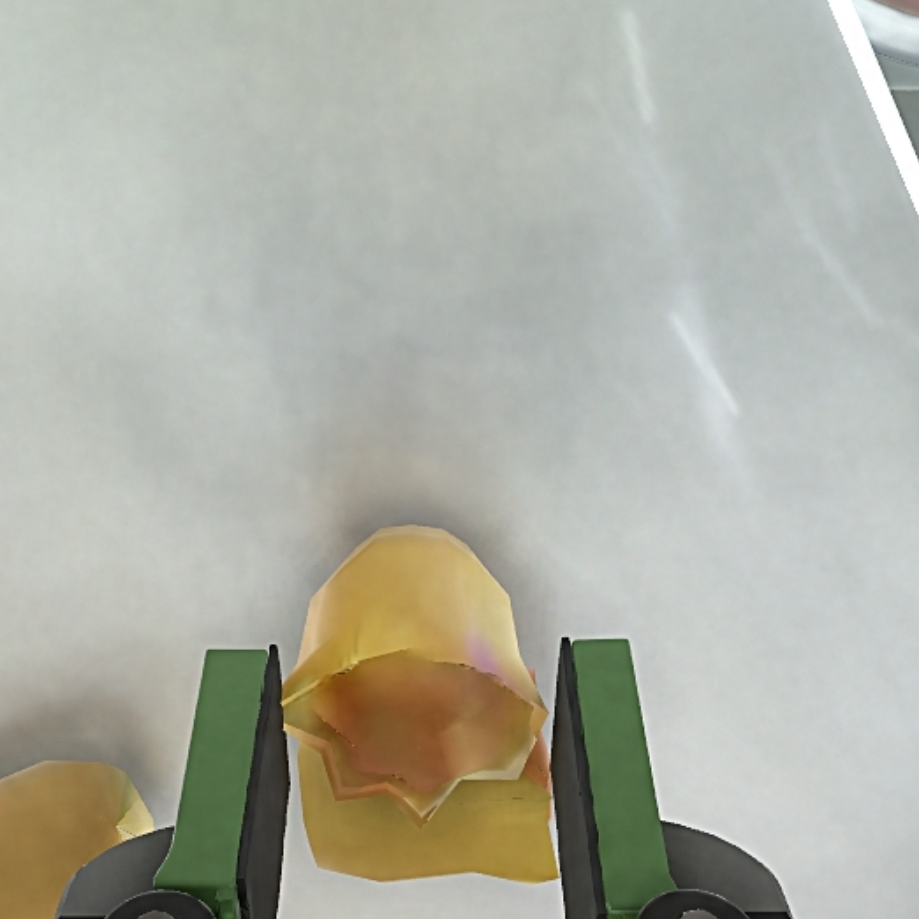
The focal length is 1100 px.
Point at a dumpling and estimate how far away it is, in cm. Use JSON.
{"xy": [451, 701], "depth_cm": 13.9}
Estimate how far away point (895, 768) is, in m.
0.194
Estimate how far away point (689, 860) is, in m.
0.115
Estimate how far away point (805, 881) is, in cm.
20.9
